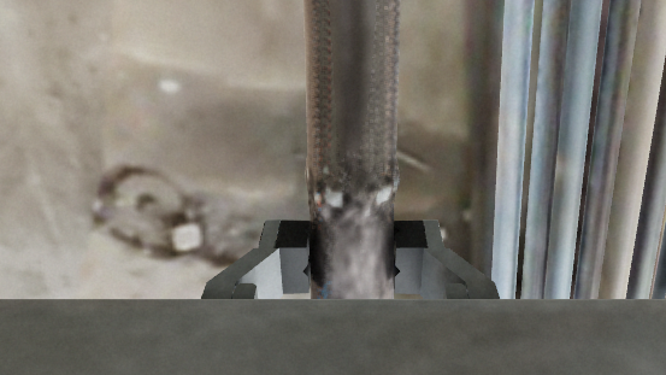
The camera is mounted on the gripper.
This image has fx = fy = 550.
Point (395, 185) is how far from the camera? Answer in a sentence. The z-distance from the camera to point (395, 185) is 16.5 centimetres.
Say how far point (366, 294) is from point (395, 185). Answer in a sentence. The 3D distance between point (366, 294) and point (395, 185) comes to 3.6 centimetres.
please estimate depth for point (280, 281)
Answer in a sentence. Point (280, 281) sits 17.1 centimetres from the camera.
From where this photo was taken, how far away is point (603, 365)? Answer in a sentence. The distance from the camera to point (603, 365) is 11.3 centimetres.
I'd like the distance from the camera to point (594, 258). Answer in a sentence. Point (594, 258) appears at a camera distance of 22.8 centimetres.
